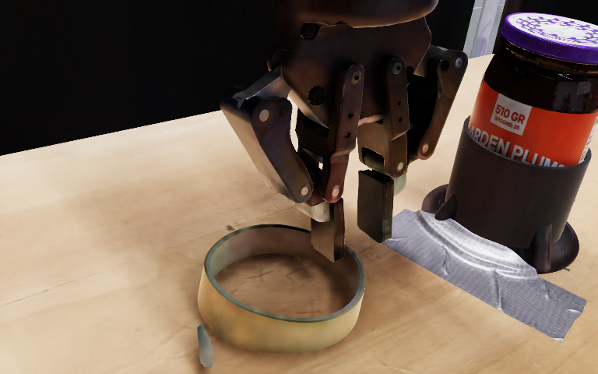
the black holder located at (454,237)–the tape roll located at (251,322) distance = 16.4 centimeters
the tape roll located at (251,322) camera depth = 28.0 centimeters
camera depth of the dark jar located at (539,128) = 34.2 centimeters
true distance the dark jar located at (539,128) to the point at (126,276) = 24.3 centimeters
